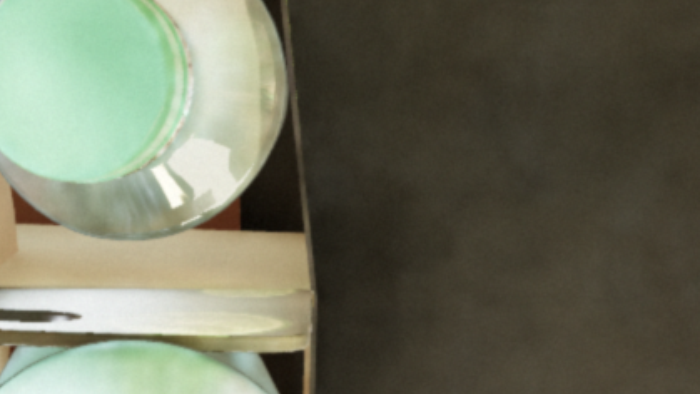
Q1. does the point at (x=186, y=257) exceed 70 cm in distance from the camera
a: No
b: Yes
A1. a

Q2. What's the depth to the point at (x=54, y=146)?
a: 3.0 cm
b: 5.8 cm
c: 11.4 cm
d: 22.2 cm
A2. d

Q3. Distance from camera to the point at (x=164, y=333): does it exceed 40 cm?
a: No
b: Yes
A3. a

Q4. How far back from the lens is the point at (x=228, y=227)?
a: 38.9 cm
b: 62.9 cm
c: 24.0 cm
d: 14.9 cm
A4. a

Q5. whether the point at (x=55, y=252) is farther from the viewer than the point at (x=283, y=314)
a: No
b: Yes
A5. b

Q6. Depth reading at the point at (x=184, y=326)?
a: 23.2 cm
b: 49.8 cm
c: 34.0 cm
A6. a

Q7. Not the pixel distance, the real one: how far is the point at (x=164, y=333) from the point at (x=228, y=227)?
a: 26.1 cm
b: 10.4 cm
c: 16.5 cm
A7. c

